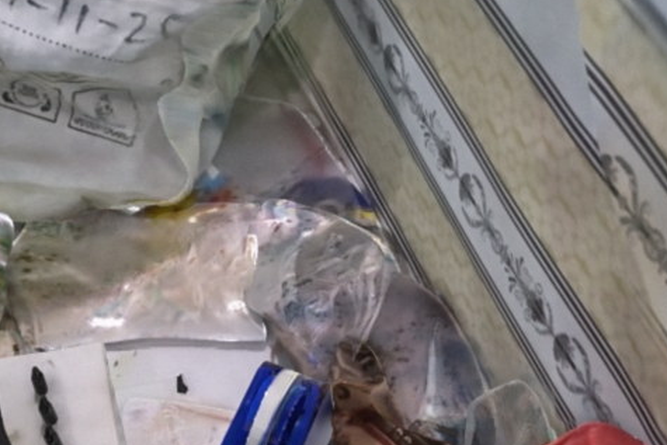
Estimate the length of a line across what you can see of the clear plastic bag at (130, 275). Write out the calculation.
Physical size: about 20.5 cm
Opposite edges: (7, 282), (253, 270)
Size in the image = sqrt((253 - 7)^2 + (282 - 270)^2) = 246 px
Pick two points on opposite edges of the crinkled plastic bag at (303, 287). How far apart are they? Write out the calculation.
Physical size: about 11.5 cm
Opposite edges: (255, 264), (374, 321)
Size in the image = sqrt((374 - 255)^2 + (321 - 264)^2) = 132 px
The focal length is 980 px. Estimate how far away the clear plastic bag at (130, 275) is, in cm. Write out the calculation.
Depth = focal length * physical size / size in the image = 980 * 20.5 / 246 = 81.7 cm
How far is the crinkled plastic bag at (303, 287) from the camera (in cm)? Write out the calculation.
Depth = focal length * physical size / size in the image = 980 * 11.5 / 132 = 85.4 cm
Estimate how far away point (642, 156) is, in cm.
49.6
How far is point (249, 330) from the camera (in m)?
0.815
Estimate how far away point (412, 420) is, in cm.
74.8
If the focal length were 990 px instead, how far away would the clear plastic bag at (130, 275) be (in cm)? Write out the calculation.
Depth = focal length * physical size / size in the image = 990 * 20.5 / 246 = 82.5 cm
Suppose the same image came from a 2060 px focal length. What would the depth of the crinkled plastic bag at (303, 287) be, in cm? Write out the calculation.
Depth = focal length * physical size / size in the image = 2060 * 11.5 / 132 = 179.5 cm
